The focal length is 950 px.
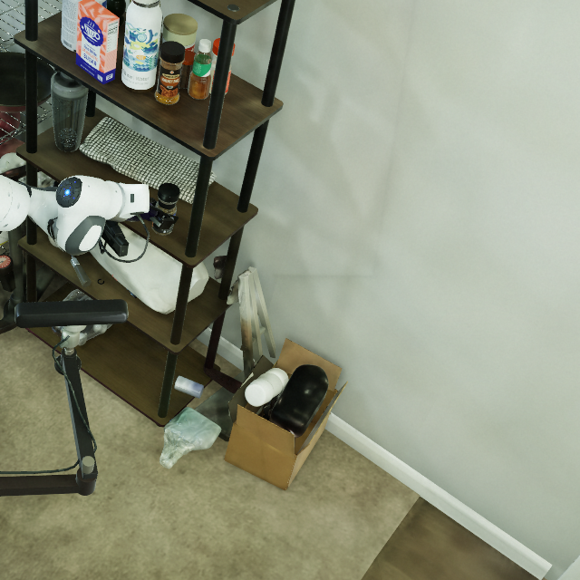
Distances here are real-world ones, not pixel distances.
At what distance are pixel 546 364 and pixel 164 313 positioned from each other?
1032 mm

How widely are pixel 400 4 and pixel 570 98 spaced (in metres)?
0.42

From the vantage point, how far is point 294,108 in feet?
7.91

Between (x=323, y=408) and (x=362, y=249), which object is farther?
(x=323, y=408)

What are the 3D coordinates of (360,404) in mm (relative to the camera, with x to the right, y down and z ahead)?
(213, 348, 2880)

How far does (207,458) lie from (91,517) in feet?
1.28

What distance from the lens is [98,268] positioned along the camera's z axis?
8.988 ft

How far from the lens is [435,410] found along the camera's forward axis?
270.8 centimetres

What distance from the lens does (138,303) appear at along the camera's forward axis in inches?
105.63

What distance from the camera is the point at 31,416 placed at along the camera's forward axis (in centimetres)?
281.9

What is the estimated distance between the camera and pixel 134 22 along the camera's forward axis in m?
2.05

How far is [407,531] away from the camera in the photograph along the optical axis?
111.45 inches

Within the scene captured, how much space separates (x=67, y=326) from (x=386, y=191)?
110.6cm

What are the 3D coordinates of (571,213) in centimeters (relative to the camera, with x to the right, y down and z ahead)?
(62.8, -17.1, 211.9)

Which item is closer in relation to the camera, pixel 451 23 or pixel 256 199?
pixel 451 23

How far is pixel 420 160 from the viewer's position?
7.464 ft

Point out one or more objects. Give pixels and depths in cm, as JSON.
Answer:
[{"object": "white bottle", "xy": [145, 38], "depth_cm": 207.5}, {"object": "grey shaker bottle", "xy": [72, 119], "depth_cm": 242.5}, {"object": "pink sugar box", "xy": [93, 20], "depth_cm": 209.0}, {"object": "brown spice jar", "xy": [166, 77], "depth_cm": 212.8}]

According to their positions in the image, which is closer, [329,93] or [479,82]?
[479,82]
